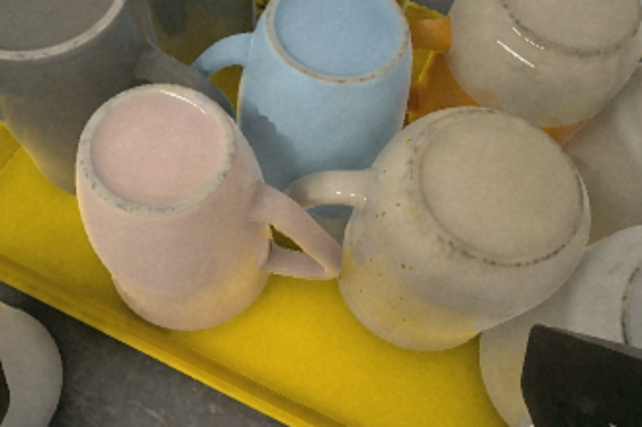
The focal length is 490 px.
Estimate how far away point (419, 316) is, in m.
0.204
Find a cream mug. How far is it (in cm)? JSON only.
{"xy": [429, 210], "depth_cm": 17.7}
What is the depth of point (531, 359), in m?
0.085
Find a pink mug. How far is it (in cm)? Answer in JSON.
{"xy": [145, 157], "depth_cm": 16.9}
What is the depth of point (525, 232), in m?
0.178
